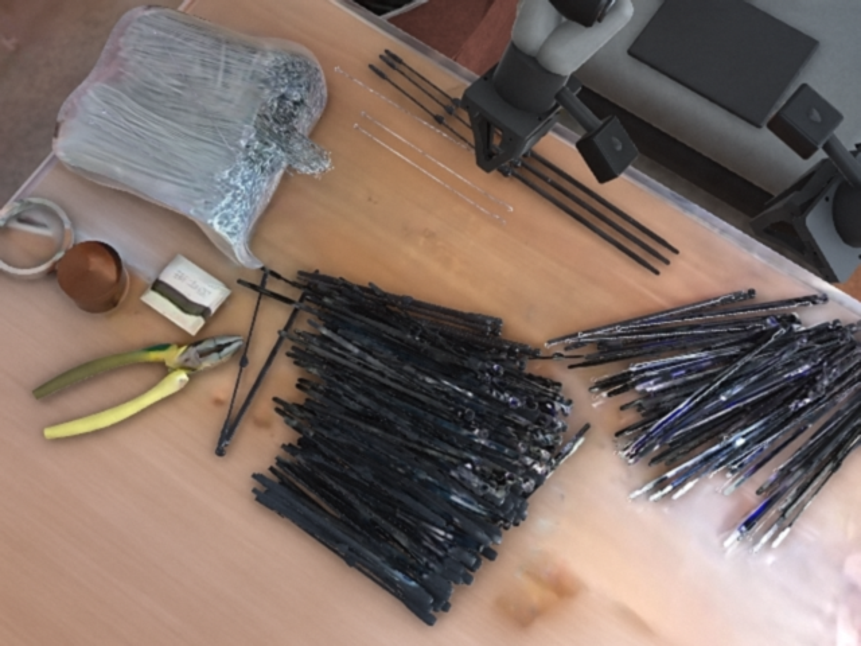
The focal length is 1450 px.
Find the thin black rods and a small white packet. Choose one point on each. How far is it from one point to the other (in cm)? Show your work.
Thin black rods: pixel (620, 378), depth ≈ 127.8 cm
Small white packet: pixel (195, 298), depth ≈ 131.2 cm
Difference in the image plane ≈ 38.7 cm
Depth difference = 131.2 − 127.8 = 3.4 cm
Distance = √(difference in the image plane² + depth difference²) = √(38.7² + 3.4²) = 38.8 cm
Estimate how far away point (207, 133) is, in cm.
129.7
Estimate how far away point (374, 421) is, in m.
1.265
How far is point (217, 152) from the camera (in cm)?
128.3
